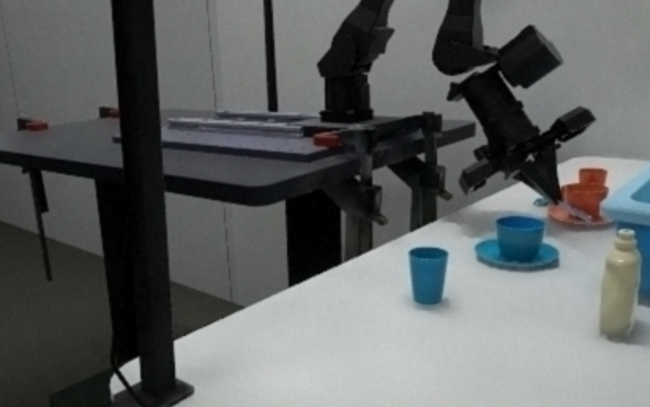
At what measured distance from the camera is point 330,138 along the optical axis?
2.978ft

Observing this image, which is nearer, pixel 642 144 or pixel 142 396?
pixel 142 396

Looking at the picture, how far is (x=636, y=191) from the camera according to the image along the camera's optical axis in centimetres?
72.7

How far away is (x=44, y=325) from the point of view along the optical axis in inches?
85.23

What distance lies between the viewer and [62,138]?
124.6cm

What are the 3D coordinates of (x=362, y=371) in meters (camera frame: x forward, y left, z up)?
(0.548, -0.031, -0.144)

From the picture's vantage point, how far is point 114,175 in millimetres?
919

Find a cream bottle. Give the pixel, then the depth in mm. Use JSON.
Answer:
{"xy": [616, 275], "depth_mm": 594}

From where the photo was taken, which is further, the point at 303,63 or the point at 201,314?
the point at 201,314

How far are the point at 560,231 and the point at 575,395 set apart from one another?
0.44 metres

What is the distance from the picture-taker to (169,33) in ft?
7.31

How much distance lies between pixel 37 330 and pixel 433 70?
5.121 ft

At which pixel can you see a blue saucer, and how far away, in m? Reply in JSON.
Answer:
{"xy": [483, 250], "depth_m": 0.833}

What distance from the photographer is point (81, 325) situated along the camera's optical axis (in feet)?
7.09

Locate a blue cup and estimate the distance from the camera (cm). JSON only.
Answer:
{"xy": [431, 287], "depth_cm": 67.2}

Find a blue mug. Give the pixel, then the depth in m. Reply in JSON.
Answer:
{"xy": [521, 245], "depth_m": 0.780}

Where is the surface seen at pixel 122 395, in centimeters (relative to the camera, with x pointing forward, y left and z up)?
(50.6, 16.5, -15.6)

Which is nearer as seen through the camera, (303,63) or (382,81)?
(382,81)

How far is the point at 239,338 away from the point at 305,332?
0.213 ft

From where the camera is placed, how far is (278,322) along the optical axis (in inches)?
25.38

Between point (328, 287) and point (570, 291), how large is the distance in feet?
0.85
